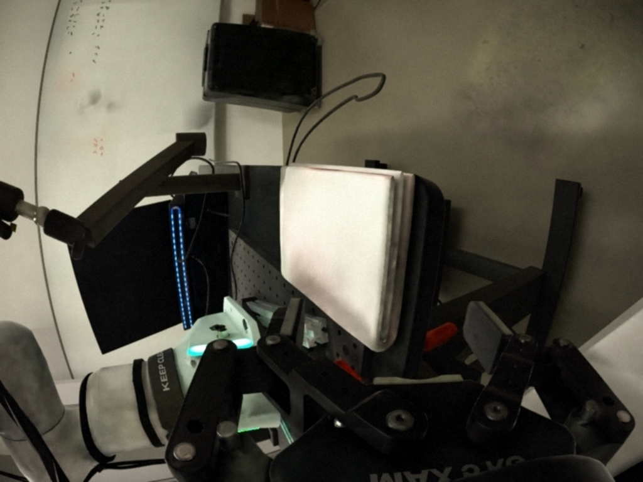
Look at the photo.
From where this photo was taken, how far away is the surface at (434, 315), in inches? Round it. About 19 in from the camera.
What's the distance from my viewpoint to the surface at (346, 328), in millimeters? It's about 245 mm away.
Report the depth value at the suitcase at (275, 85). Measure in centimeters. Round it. Depth: 153 cm.
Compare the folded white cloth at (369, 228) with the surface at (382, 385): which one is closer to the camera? The surface at (382, 385), it seems.
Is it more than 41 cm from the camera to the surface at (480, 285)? yes
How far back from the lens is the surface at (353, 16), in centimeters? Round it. Around 133 cm.
